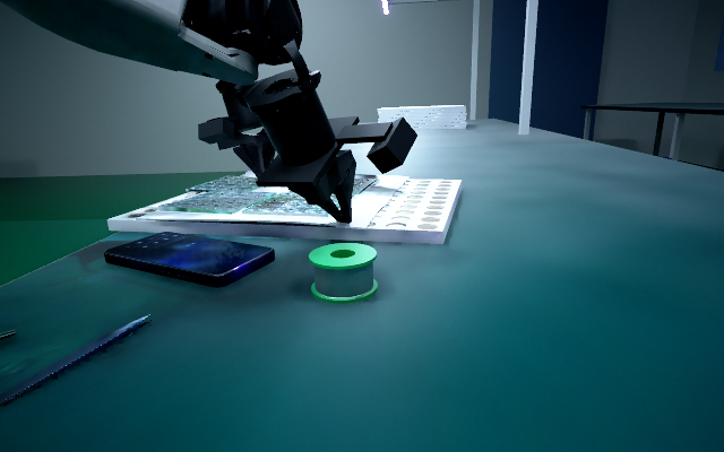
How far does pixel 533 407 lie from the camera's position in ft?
0.690

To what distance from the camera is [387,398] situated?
0.221 metres

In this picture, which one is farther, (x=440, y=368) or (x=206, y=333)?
(x=206, y=333)

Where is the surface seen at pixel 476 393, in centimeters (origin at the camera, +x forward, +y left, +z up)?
(22.1, -5.9, -8.7)

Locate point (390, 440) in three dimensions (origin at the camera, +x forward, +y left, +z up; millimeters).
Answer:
(194, -13, -97)

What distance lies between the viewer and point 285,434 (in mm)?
199

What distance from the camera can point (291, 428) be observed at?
203 mm

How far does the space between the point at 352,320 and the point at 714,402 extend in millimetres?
201

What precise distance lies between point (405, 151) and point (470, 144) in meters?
1.083

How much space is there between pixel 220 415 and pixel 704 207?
0.620 meters

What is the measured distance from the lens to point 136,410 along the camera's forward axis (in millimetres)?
219

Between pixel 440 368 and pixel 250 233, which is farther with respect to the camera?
pixel 250 233

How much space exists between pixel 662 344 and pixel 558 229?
23.6cm

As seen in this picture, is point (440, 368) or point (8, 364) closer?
point (440, 368)

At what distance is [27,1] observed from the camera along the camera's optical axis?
281 mm

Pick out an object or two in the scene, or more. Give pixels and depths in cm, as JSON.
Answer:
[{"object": "black phone", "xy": [212, 271], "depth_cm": 36.5}, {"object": "circuit board panel", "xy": [214, 184], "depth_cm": 71.8}, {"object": "tweezers", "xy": [18, 390], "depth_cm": 23.4}, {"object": "solder reel", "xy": [332, 271], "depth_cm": 32.2}]

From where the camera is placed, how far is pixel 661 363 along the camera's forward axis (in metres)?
0.240

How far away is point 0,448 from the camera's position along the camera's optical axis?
0.649 feet
